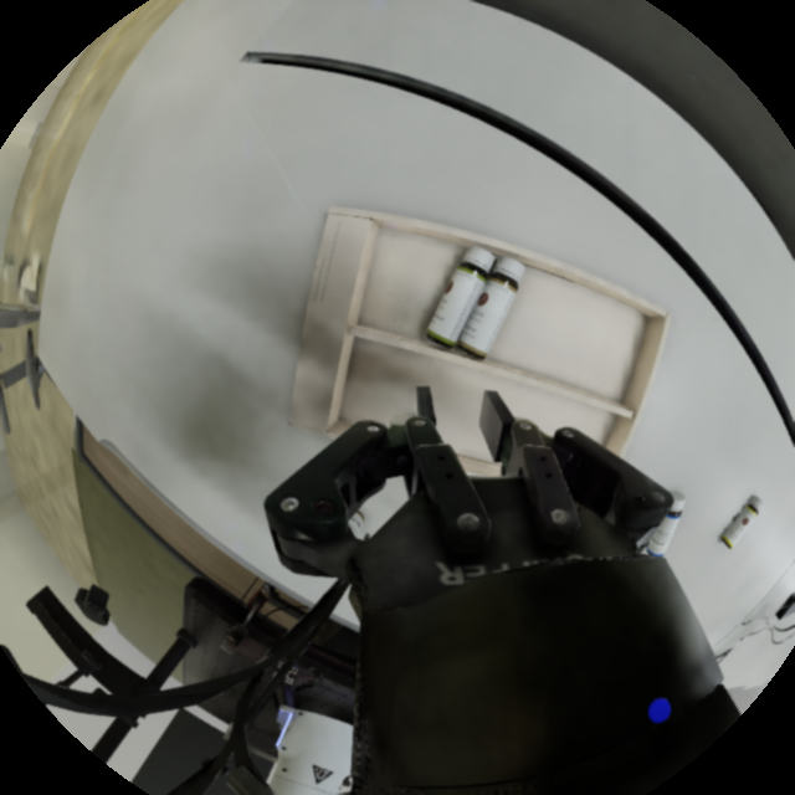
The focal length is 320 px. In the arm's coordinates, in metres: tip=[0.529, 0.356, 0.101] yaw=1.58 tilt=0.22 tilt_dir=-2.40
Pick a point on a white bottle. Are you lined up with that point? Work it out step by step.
White bottle: pixel (482, 336)
Going straight down, the gripper lands at: (453, 374)
Gap right in the image: about 0.018 m
Gap up in the image: about 0.035 m
Image right, in the arm's axes = (cos(yaw), sin(yaw)) = (cos(1.58), sin(1.58)) = (-0.009, 1.000)
Image up, in the arm's axes = (-sin(yaw), cos(yaw)) = (-1.000, -0.009)
Move = gap right * image right + gap up * image up = 0.018 * (-0.009, 1.000) + 0.035 * (-1.000, -0.009) = (-0.035, 0.018) m
New position = tip + move = (0.529, 0.356) + (-0.035, 0.018) = (0.494, 0.374) m
Length of the move = sqrt((-0.035)^2 + 0.018^2) = 0.039 m
Lined up (within 0.02 m)? 0.039 >= 0.02, so no
